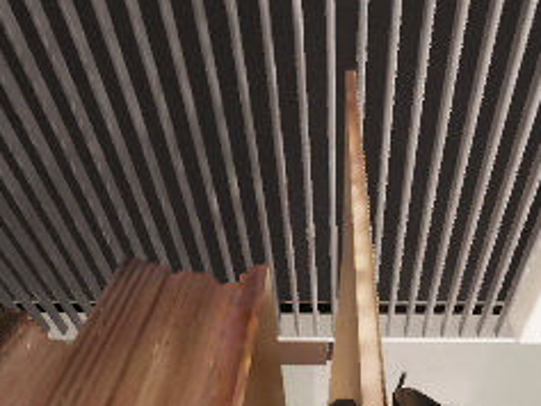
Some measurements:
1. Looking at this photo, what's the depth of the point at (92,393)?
Approximately 200 millimetres
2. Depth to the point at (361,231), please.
Approximately 101 millimetres
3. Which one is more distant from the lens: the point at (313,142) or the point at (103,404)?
The point at (313,142)
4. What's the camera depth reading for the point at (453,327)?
Approximately 351 millimetres
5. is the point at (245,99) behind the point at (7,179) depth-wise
No
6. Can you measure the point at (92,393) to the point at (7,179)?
Approximately 141 millimetres
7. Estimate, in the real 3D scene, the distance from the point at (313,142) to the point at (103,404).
Approximately 159 millimetres
